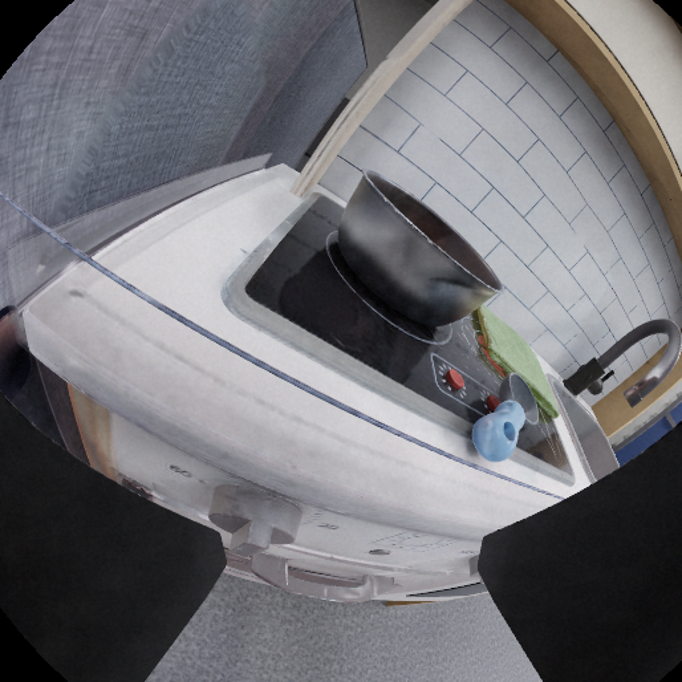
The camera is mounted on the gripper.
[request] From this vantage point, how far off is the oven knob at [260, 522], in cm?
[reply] Estimated at 10.2 centimeters.
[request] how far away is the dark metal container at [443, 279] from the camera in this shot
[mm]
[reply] I'd estimate 143 millimeters.
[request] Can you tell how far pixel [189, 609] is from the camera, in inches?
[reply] 1.7 inches, roughly.
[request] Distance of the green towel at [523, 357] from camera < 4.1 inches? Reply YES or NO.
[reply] NO
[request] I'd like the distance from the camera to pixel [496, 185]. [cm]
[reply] About 26.2 centimeters from the camera.
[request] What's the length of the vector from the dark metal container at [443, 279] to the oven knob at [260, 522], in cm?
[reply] 13.5 centimeters
